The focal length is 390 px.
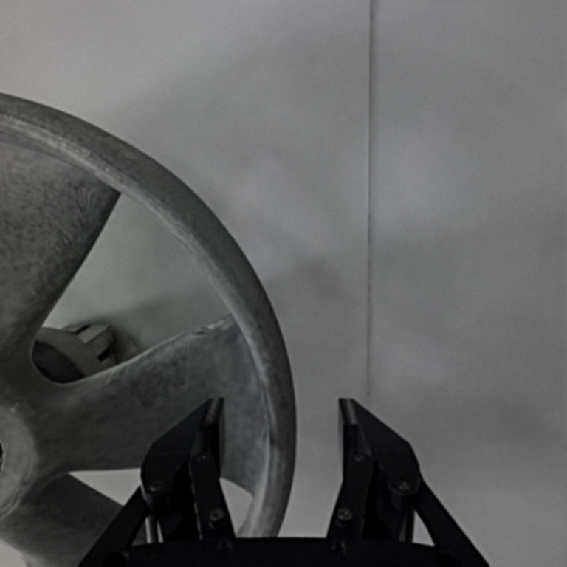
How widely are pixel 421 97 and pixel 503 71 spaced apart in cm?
5.3

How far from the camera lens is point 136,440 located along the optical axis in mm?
183

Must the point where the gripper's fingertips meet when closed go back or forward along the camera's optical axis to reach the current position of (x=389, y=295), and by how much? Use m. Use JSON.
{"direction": "forward", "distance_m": 0.107}

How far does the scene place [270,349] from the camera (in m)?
0.158

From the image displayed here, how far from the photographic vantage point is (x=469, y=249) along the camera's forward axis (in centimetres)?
27.5

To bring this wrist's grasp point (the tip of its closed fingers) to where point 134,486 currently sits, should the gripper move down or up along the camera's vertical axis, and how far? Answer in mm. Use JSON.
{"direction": "down", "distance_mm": 101}

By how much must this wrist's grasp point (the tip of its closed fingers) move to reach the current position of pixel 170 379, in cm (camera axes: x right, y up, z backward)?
(-5.2, 1.6, -1.2)

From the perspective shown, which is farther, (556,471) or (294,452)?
(556,471)

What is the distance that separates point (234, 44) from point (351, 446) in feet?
0.781

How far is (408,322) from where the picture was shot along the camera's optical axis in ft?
0.936

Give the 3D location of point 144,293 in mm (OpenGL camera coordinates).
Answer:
(-99, -7, -280)

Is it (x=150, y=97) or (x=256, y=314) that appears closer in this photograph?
(x=256, y=314)

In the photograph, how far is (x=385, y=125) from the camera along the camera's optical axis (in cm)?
25.6

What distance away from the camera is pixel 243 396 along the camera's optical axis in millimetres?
192

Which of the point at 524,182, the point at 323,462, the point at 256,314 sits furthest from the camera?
the point at 323,462

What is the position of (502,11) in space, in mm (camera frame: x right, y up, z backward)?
(135, 168, -243)

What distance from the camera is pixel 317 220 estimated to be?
268 millimetres

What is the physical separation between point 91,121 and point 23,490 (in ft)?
0.698

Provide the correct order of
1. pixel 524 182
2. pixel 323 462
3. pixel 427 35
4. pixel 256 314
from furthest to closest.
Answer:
pixel 323 462 > pixel 524 182 > pixel 427 35 > pixel 256 314

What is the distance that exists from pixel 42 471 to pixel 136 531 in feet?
0.299

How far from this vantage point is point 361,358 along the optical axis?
290 mm

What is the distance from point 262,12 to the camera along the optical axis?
9.50 inches

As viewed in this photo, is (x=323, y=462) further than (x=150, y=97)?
Yes

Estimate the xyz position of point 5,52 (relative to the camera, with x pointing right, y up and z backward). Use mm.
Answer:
(-174, 145, -247)

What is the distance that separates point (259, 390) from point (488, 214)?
0.650ft

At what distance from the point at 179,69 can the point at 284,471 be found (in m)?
0.239

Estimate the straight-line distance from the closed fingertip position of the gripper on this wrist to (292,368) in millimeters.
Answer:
118
